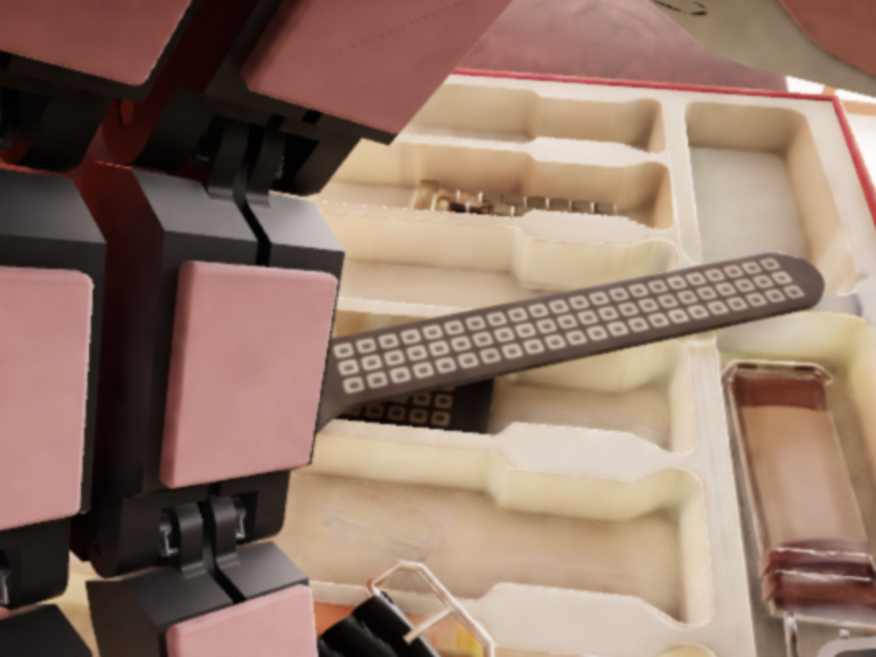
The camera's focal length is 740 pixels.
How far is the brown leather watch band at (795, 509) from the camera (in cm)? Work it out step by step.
Real span ≈ 2.8 cm
Edges: (752, 521), (854, 494)
Span in pixels = √((854 - 752)² + (521 - 494)²) = 106 px
Depth = focal length · real span / span in pixels = 740 · 2.8 / 106 = 19.5 cm
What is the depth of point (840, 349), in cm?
21.8
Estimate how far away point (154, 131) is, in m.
0.09
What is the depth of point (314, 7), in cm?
7.2
